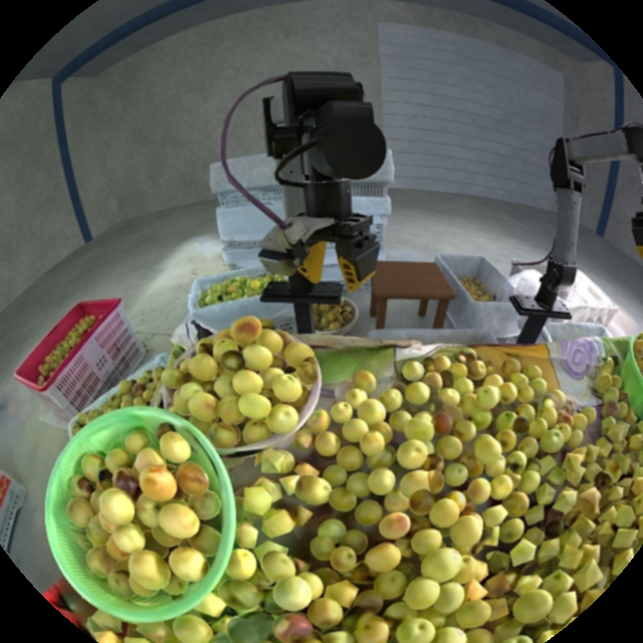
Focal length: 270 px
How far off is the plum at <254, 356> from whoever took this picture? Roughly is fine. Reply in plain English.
About 13 in from the camera.
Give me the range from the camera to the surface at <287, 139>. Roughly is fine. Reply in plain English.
Somewhere near 17 in.
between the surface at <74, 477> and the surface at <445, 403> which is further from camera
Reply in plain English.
The surface at <445, 403>, by depth.
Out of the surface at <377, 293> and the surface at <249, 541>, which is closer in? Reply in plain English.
The closer one is the surface at <249, 541>.
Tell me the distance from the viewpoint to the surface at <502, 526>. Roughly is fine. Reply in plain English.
About 9 in.
